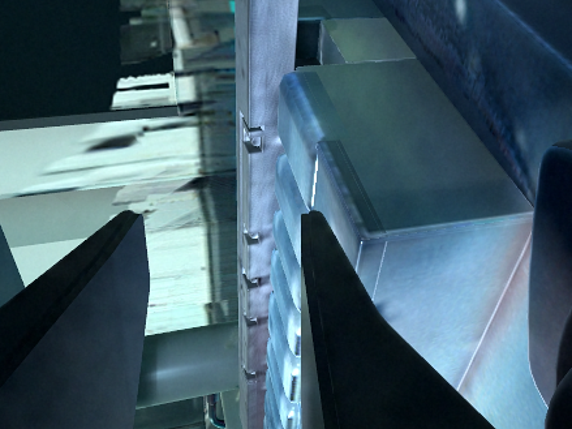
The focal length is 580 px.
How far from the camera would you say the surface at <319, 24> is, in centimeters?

15.0 cm

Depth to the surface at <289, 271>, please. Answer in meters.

0.145 m

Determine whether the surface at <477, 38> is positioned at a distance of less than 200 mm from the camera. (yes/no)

yes

